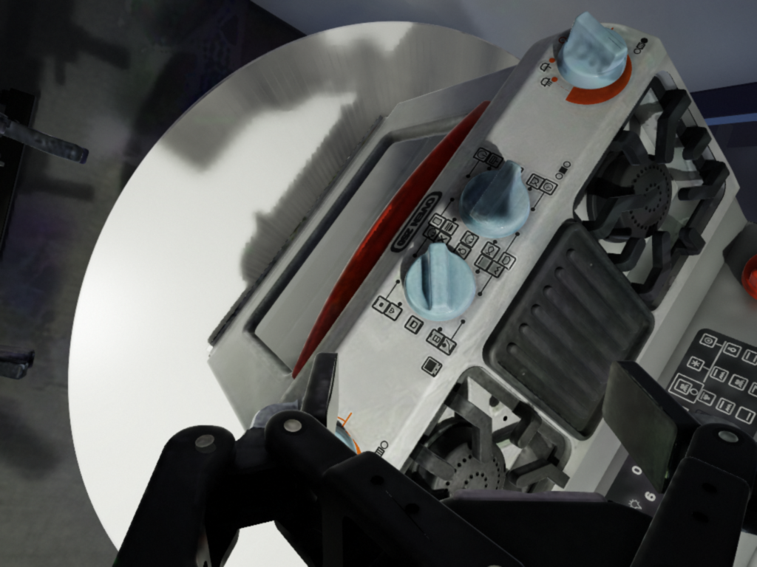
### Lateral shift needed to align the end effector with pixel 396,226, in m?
left: 0.017 m

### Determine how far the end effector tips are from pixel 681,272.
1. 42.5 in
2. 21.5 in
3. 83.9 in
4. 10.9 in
4. 10.9 in

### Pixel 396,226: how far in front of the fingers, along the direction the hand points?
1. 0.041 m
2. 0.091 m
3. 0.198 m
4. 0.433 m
3. 0.198 m

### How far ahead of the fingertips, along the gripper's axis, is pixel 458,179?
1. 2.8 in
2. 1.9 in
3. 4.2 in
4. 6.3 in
4. 6.3 in

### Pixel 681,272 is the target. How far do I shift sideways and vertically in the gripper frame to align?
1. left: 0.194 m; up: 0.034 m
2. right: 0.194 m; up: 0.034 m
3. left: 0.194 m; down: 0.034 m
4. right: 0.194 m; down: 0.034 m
4. right: 0.194 m; down: 0.034 m

